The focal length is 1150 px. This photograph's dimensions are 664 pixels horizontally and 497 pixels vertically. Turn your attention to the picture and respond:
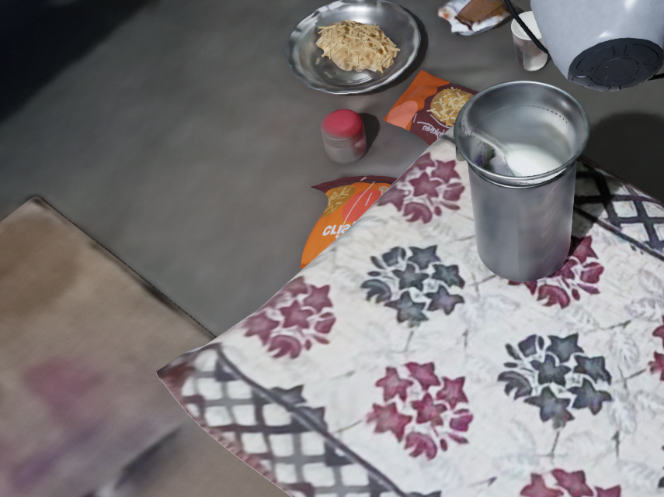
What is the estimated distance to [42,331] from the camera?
135.7cm

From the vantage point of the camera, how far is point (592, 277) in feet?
3.686

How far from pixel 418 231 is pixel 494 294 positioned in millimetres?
111

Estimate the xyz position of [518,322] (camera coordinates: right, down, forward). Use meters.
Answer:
(0.179, 0.072, 1.105)

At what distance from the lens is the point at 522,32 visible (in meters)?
1.494

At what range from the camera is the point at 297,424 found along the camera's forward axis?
1073mm

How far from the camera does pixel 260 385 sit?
110.4 centimetres

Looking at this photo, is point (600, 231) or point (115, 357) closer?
point (600, 231)

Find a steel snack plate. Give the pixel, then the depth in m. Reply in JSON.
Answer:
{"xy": [335, 82], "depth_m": 1.540}

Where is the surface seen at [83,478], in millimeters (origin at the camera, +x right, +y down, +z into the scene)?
(-268, 249, 1233)

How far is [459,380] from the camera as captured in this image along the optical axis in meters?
1.077

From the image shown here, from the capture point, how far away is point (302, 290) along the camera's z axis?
1163mm

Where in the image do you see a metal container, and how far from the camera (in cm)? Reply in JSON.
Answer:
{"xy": [515, 226], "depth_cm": 105.1}

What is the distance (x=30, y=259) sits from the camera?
142.2cm

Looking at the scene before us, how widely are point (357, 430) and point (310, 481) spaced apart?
2.58 inches

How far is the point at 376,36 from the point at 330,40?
63 mm

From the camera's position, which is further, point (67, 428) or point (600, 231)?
point (67, 428)

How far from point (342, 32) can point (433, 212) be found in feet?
1.494

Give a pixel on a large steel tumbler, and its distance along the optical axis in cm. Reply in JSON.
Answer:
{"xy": [495, 146], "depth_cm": 108.7}

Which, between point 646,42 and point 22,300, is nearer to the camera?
point 646,42
